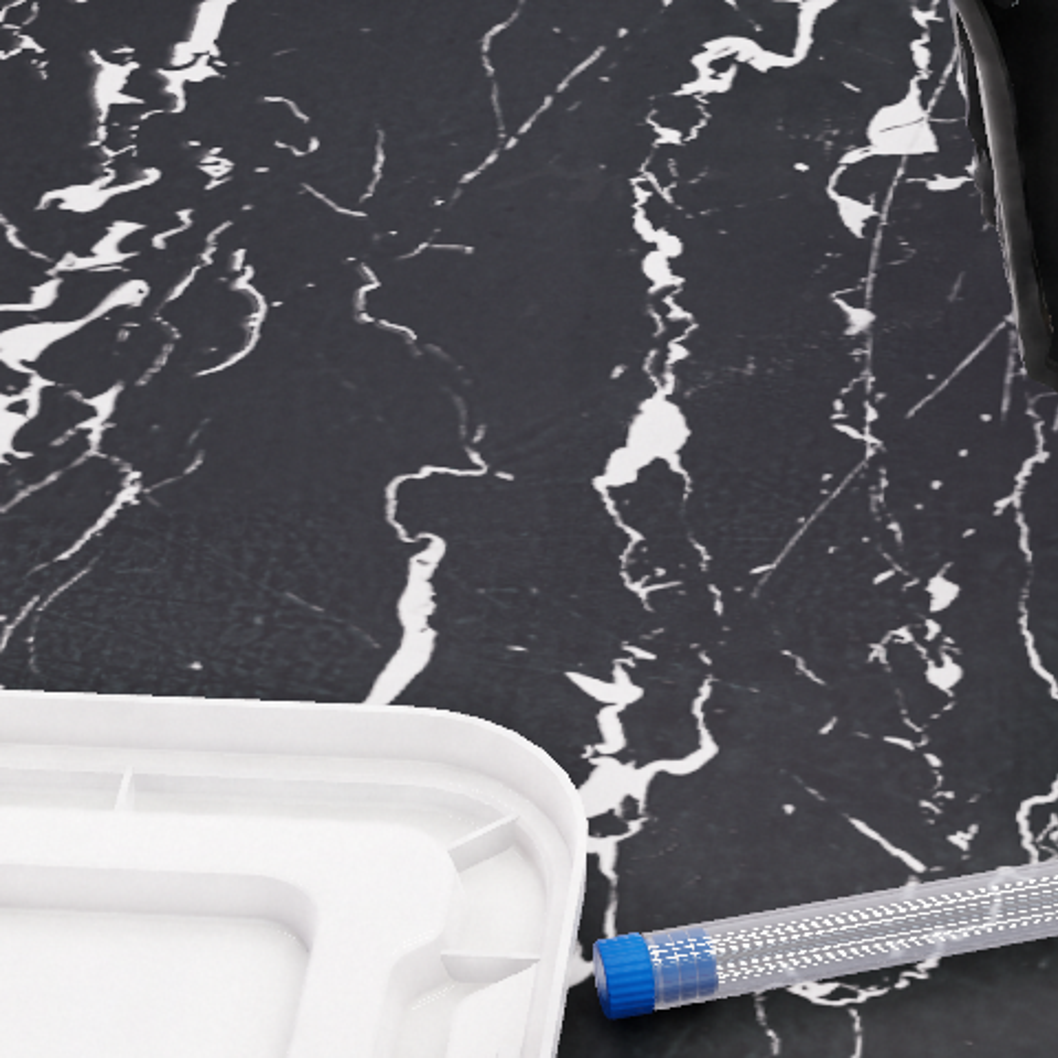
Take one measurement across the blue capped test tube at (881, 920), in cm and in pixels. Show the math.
Actual size ~ 1.2 cm
Edges: (876, 893), (890, 967)
Size in the image = sqrt((890 - 876)**2 + (967 - 893)**2) = 75 px
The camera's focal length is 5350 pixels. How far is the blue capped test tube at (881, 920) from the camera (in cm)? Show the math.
Depth = focal length * actual size / size in the image = 5350 * 1.2 / 75 = 85.6 cm
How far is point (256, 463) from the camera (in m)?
0.96
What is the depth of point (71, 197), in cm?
102.6
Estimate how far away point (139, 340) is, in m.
0.99
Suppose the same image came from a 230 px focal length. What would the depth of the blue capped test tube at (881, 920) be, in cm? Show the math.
Depth = focal length * actual size / size in the image = 230 * 1.2 / 75 = 3.7 cm
